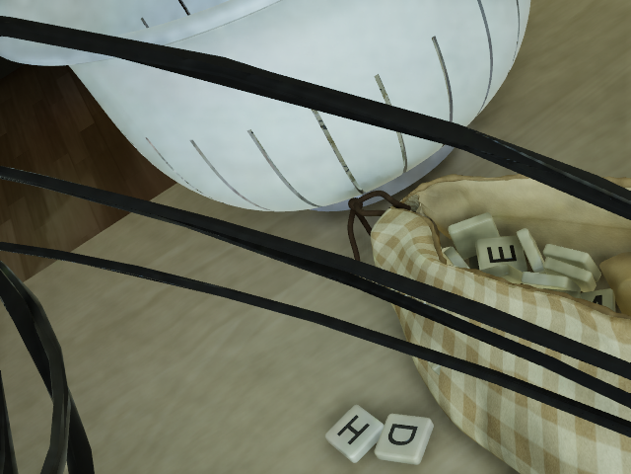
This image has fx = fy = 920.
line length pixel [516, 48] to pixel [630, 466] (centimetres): 21.4
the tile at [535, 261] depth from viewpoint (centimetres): 36.6
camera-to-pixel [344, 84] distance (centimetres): 36.5
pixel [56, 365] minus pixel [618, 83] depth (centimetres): -31.2
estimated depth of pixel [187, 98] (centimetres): 37.0
